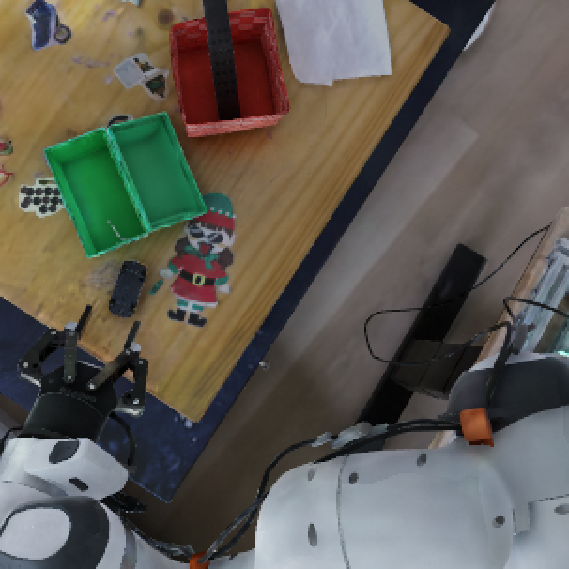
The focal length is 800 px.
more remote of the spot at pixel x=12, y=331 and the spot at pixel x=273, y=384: the spot at pixel x=273, y=384
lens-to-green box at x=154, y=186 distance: 39 inches
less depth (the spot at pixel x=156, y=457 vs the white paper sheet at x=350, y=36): the white paper sheet at x=350, y=36
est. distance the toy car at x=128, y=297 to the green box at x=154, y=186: 5 inches
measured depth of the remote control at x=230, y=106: 39 inches
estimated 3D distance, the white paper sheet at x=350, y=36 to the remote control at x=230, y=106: 7 inches
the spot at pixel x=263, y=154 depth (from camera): 40 inches
